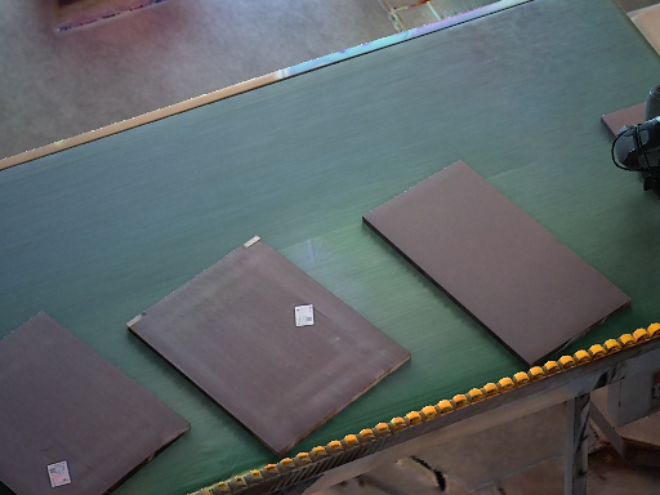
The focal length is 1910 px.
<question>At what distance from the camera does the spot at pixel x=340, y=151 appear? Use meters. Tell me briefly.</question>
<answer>Depth: 4.74 metres.</answer>
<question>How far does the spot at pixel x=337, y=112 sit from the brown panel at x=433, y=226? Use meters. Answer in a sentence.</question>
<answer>The distance is about 0.50 metres.</answer>
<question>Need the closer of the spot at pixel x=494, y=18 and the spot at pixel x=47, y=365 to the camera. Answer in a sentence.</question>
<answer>The spot at pixel x=47, y=365 is closer to the camera.</answer>
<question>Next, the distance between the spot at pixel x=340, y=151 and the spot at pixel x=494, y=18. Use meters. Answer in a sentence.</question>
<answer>My estimate is 0.63 metres.</answer>
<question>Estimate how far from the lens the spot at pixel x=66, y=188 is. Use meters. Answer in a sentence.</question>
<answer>Its depth is about 4.72 metres.</answer>
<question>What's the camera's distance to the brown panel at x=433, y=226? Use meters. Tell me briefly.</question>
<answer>Around 4.51 metres.</answer>
